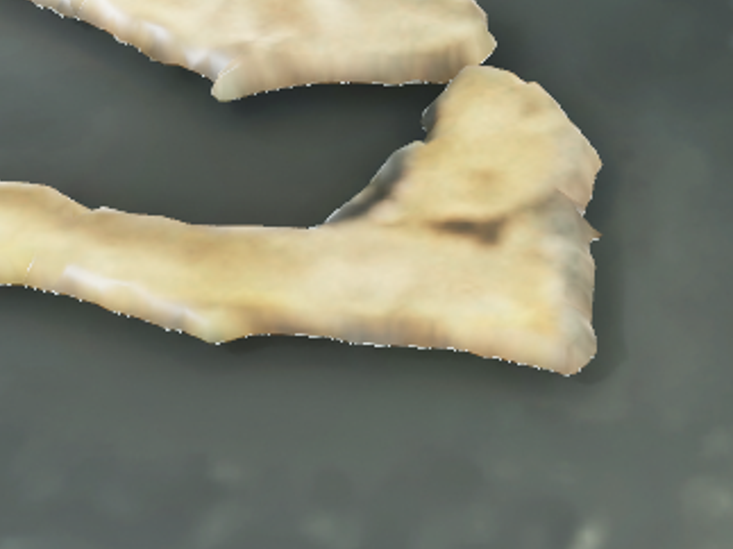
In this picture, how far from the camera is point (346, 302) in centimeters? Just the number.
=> 22.3
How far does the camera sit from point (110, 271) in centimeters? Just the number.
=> 22.9
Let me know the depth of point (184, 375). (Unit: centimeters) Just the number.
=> 22.5
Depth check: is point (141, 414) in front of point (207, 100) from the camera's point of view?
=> Yes.
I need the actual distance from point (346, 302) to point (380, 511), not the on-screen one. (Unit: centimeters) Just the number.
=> 2.8
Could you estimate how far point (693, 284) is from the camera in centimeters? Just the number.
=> 22.8
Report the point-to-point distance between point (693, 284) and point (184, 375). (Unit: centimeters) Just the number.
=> 6.6
